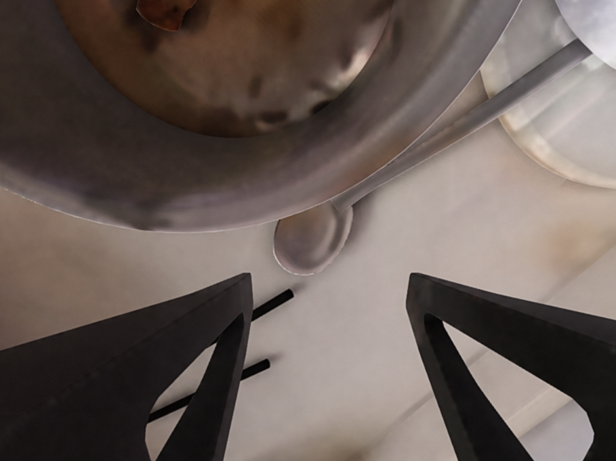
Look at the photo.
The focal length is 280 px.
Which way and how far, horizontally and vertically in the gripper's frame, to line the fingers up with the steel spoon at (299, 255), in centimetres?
In the end effector's frame, pointing the fingers straight at the steel spoon at (299, 255) calls for a shift of 1.2 cm left and 1.7 cm down.

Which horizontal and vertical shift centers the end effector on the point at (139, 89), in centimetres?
It needs 9.0 cm left and 7.0 cm up.

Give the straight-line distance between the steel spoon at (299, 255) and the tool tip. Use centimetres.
My estimate: 6.5 cm.

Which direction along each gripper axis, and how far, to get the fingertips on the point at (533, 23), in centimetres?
9.0 cm right, 9.6 cm up and 5.9 cm forward to reach the point at (533, 23).

